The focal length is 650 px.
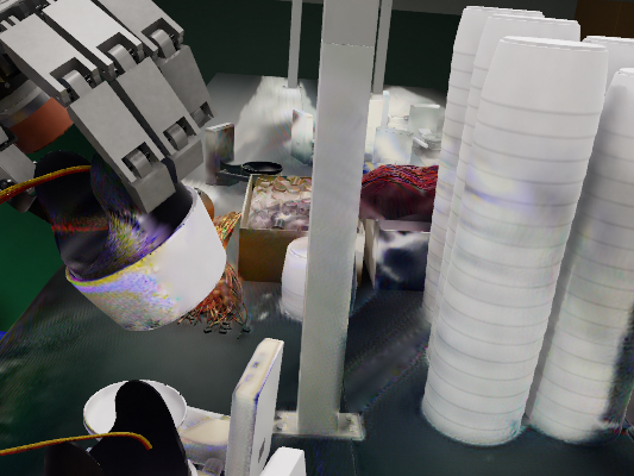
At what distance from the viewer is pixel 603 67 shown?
58.9 cm

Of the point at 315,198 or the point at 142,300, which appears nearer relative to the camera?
the point at 142,300

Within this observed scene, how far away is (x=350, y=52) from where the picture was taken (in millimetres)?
555

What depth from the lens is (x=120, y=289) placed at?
0.441 metres

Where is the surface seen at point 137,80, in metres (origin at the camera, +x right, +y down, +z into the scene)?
(-0.110, -0.097, 0.397)

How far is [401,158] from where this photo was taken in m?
1.679

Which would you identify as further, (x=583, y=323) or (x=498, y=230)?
(x=583, y=323)

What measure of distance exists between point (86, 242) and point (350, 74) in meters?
0.260

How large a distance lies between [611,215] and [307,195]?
65.9 centimetres

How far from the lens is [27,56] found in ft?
1.247

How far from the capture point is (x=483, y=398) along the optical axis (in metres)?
0.701

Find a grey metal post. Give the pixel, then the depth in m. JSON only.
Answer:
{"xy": [322, 382], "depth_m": 0.684}

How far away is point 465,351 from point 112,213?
0.421m

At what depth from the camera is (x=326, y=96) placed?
569 mm

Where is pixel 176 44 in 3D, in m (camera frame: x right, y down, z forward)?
(-0.093, -0.128, 0.429)

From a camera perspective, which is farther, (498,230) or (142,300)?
(498,230)

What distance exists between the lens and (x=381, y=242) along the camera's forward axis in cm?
105.3

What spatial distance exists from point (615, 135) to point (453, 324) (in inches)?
9.89
